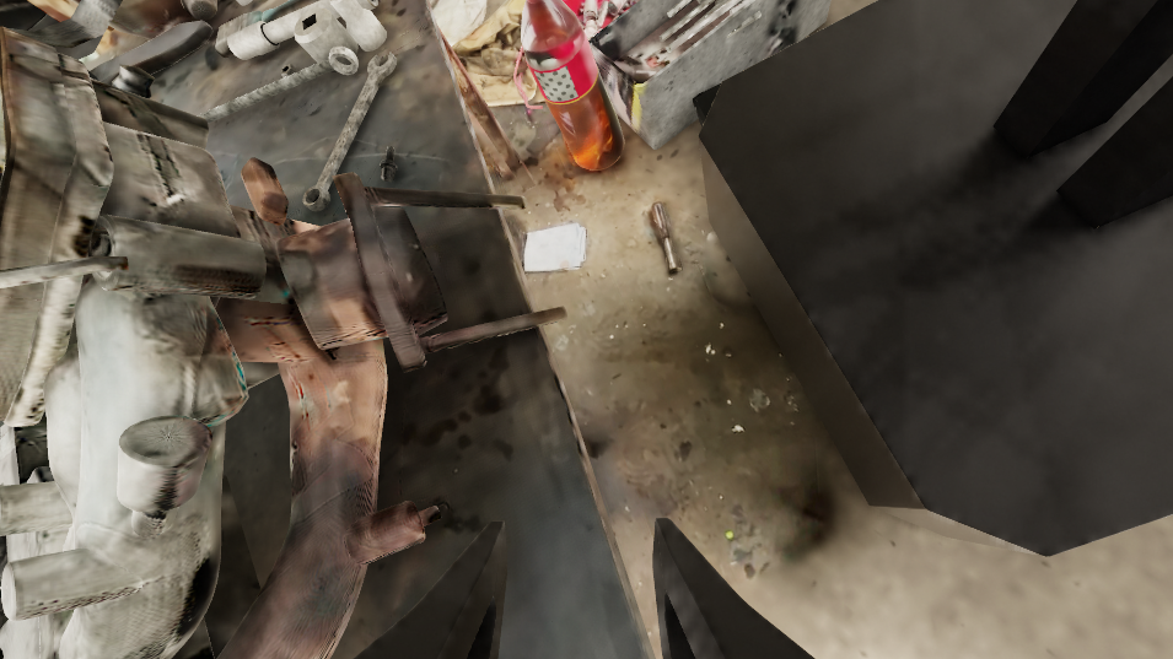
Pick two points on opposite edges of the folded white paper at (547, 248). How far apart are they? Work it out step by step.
Physical size ≈ 12.4 cm
Opposite edges: (523, 252), (585, 243)
Size in pixels = √((585 − 523)² + (252 − 243)²) = 63 px
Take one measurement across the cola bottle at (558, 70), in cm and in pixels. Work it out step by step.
Physical size ≈ 10.0 cm
Opposite edges: (534, 80), (593, 57)
Size in pixels = √((593 − 534)² + (80 − 57)²) = 63 px
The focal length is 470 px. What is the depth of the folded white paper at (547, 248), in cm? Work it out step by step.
Distance = focal length × physical size / size in pixels = 470 × 12.4 / 63 = 92.5 cm
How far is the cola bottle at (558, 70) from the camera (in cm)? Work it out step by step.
Distance = focal length × physical size / size in pixels = 470 × 10.0 / 63 = 74.6 cm
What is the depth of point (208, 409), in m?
0.15
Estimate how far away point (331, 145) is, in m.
0.37
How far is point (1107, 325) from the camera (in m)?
0.42
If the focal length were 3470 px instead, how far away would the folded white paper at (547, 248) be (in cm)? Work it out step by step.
Distance = focal length × physical size / size in pixels = 3470 × 12.4 / 63 = 683.0 cm
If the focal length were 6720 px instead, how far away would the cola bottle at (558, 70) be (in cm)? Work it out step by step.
Distance = focal length × physical size / size in pixels = 6720 × 10.0 / 63 = 1066.7 cm
